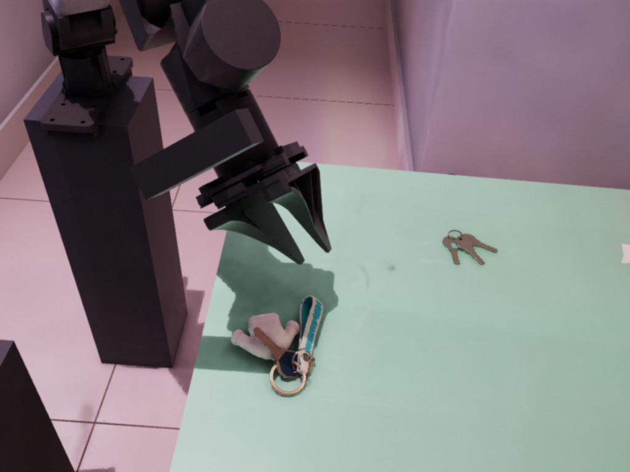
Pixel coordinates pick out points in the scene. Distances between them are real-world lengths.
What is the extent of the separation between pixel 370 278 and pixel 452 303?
0.086 meters

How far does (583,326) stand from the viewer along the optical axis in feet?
1.934

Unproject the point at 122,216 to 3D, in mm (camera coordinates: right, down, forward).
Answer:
(-294, -30, 918)

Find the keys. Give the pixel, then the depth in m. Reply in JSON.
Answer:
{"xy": [465, 239], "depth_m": 0.666}

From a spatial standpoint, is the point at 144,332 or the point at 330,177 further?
the point at 144,332

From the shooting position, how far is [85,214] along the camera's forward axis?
0.920 metres

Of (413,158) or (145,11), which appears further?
(413,158)

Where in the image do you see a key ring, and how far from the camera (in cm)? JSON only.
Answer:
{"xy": [270, 331], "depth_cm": 52.5}

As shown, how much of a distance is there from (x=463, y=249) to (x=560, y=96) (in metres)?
0.760

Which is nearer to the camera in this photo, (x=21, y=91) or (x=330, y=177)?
(x=330, y=177)

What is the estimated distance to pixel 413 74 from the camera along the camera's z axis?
1657mm

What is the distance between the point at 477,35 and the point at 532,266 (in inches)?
27.02

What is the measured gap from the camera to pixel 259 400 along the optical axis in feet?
1.656

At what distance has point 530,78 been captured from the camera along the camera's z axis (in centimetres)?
123.4

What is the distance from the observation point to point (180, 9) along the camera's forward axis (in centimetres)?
43.9

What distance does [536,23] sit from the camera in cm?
115.7

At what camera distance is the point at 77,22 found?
0.740m

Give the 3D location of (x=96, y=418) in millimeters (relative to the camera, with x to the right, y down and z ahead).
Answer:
(-396, 331, 1094)

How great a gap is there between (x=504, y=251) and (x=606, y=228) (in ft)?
0.466
